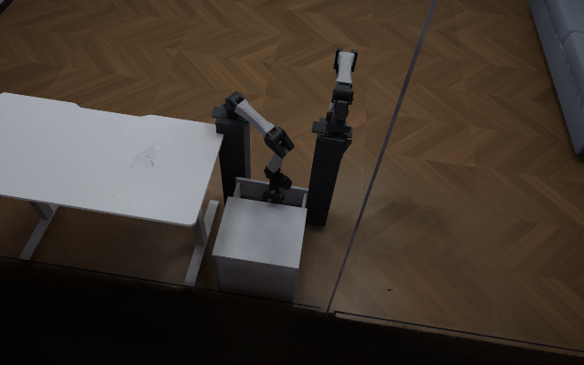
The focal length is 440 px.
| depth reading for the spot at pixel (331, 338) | 7.8 feet |
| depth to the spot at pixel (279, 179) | 7.5 feet |
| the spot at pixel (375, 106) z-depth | 11.4 feet |
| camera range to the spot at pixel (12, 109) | 7.3 feet |
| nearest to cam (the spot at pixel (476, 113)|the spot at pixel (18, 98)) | the spot at pixel (18, 98) |
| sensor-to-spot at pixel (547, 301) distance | 8.5 feet |
